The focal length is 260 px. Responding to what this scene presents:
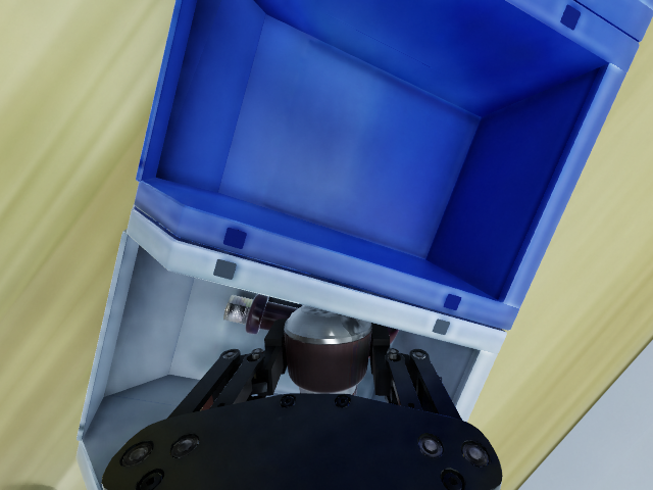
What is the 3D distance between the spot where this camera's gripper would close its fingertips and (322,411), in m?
0.056

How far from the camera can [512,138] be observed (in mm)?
129

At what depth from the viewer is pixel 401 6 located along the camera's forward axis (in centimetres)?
10.5

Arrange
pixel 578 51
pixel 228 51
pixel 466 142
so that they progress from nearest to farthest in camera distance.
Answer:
pixel 578 51 → pixel 228 51 → pixel 466 142

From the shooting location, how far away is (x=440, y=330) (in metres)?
0.106

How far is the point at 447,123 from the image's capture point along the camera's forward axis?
0.534 ft

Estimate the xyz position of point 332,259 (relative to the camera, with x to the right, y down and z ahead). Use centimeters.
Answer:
(0.2, 0.6, 9.7)

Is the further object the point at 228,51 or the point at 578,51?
the point at 228,51

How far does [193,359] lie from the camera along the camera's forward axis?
0.598 ft

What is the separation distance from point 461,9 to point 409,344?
17.0 centimetres

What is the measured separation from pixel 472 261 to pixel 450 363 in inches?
2.09

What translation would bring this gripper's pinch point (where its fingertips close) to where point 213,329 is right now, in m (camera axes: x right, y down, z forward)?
(-0.075, 0.008, 0.049)

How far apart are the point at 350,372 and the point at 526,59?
0.497ft

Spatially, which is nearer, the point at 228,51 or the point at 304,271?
the point at 304,271

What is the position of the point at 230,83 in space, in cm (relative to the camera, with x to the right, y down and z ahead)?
(-5.1, -8.6, 14.5)

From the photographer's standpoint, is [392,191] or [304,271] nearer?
[304,271]

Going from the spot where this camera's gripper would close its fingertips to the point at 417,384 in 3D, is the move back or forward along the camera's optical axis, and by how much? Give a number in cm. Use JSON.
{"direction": "back", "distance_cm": 3.6}

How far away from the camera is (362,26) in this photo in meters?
0.125

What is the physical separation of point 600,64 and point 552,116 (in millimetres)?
21

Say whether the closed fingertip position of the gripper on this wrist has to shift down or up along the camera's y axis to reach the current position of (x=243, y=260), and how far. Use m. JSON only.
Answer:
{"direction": "up", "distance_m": 0.041}

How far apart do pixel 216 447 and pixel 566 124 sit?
0.540 ft

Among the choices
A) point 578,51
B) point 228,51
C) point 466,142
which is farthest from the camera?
point 466,142

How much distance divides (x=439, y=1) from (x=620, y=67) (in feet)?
0.244

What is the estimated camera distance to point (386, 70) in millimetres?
154

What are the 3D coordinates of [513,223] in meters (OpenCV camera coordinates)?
(0.086, -0.010, 0.113)

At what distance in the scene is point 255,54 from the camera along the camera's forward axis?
0.492 ft

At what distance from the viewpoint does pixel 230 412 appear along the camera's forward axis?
76 mm
